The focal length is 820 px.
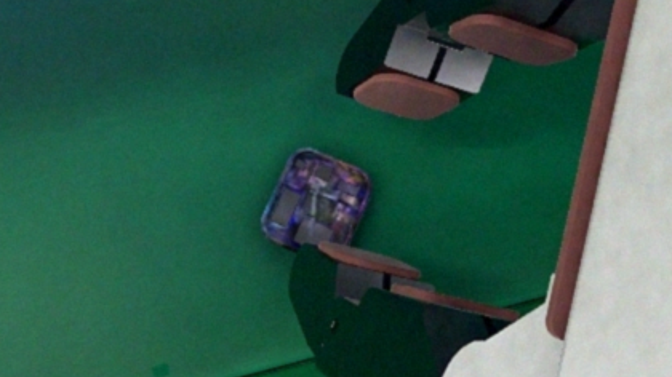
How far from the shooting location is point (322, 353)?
233mm

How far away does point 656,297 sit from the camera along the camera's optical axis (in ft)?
0.373

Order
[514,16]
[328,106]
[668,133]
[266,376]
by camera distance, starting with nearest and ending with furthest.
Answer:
[668,133]
[514,16]
[266,376]
[328,106]

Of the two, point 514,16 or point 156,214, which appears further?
point 156,214

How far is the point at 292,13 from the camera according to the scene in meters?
0.357

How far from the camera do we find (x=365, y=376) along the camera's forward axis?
0.201m

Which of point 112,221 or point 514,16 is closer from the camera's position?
point 514,16

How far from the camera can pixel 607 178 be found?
5.13 inches

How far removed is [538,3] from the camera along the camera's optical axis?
0.636 feet

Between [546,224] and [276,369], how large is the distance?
0.419ft

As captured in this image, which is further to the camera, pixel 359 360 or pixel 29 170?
pixel 29 170

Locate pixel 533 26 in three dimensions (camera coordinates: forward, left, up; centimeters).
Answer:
(20.8, -4.9, 4.0)

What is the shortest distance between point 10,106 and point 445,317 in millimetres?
237

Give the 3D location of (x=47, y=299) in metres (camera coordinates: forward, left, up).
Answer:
(0.329, 0.119, -0.046)

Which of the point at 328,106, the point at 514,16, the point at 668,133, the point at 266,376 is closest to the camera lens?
the point at 668,133

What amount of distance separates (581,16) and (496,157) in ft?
0.513

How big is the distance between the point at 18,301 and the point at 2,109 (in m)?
0.083

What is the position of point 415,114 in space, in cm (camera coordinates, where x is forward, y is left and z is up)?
(28.2, -2.7, 2.5)

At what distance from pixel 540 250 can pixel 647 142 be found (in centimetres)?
22.6

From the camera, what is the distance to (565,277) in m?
0.132

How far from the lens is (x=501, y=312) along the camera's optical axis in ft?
0.651

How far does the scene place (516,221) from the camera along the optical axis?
0.346 meters

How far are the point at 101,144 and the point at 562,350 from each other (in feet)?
0.839
